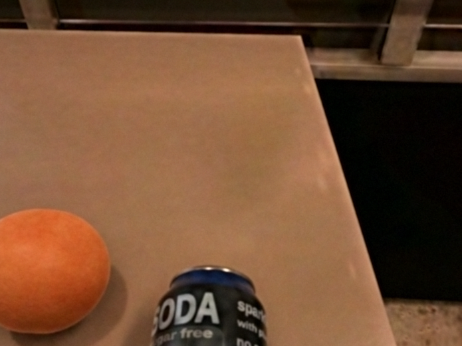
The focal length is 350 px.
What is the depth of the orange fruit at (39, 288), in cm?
20.6
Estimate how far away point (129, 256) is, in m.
0.282
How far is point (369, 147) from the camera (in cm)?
74.2
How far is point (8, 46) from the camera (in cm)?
55.2
